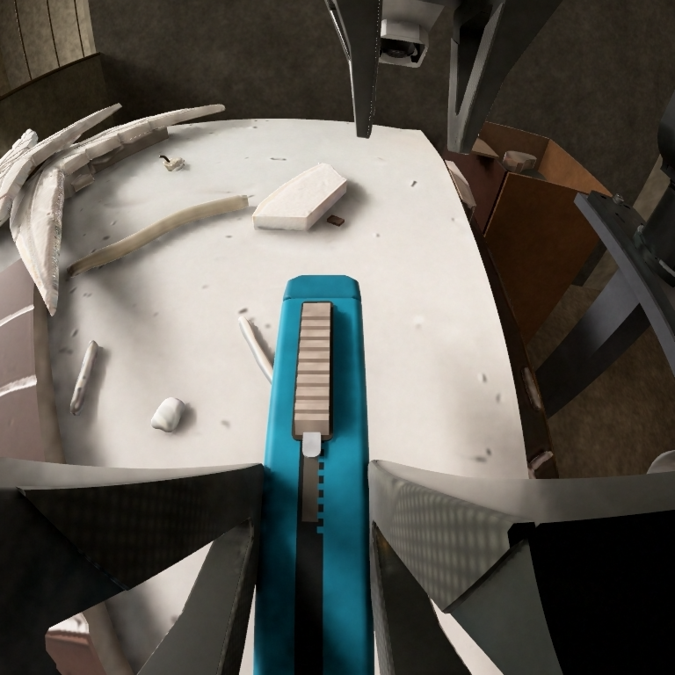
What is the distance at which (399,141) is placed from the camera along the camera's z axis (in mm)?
276

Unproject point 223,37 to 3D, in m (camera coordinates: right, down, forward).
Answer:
(-0.243, -0.641, 0.502)

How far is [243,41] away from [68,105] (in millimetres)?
412

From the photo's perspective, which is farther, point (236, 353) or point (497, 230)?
point (497, 230)

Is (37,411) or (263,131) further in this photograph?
(263,131)

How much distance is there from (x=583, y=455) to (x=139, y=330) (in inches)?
35.09

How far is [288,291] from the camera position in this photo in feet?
0.33

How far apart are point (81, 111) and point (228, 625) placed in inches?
36.71

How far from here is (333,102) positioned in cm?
63.6

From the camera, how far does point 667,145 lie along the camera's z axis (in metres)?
0.13

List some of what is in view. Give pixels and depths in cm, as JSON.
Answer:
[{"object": "beige curved strip", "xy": [201, 213], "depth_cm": 18.1}, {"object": "white palm leaves", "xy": [48, 182], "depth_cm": 17.0}, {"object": "blue utility knife", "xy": [297, 616], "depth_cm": 4.8}, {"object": "narrow blotchy strip", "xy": [92, 346], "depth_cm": 12.4}, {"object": "white offcut block", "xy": [289, 207], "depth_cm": 17.9}]

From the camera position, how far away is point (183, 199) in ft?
0.66

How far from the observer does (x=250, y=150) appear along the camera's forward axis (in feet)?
0.82

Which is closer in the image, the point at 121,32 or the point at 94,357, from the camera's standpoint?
the point at 94,357

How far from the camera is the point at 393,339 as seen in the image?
141 mm

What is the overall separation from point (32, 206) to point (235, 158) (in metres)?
0.16

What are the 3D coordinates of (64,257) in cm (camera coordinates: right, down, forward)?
(-17.5, -5.1, 16.7)

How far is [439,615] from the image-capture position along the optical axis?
78 millimetres
